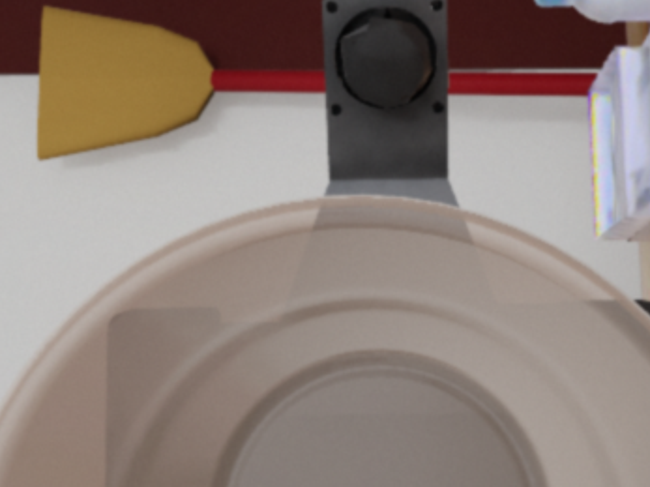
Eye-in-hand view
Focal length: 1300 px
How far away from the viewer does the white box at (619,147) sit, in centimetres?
94.4 centimetres
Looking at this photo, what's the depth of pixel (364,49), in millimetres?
253 millimetres
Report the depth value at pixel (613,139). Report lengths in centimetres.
98.2 centimetres
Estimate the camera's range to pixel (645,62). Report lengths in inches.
34.8 inches
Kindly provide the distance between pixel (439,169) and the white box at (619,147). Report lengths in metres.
0.704 metres
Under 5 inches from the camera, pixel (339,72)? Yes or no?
no
